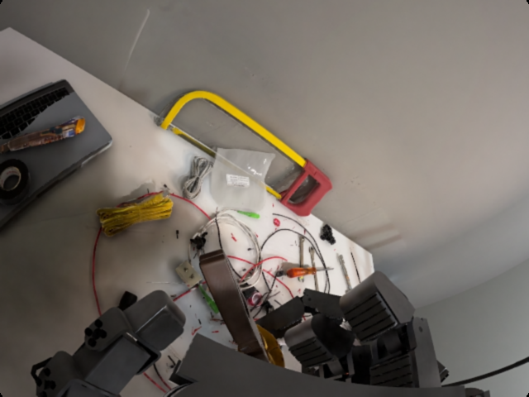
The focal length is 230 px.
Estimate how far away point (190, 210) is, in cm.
40.3
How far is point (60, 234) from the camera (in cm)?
22.6
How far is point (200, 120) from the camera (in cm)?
46.4
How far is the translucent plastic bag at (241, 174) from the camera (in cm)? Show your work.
True size ≈ 13.4 cm
Endpoints: (237, 207), (245, 149)
Size in pixels = √((245 − 237)² + (207 − 149)²) = 59 px
Distance = focal length × true size / size in pixels = 230 × 13.4 / 59 = 52.2 cm
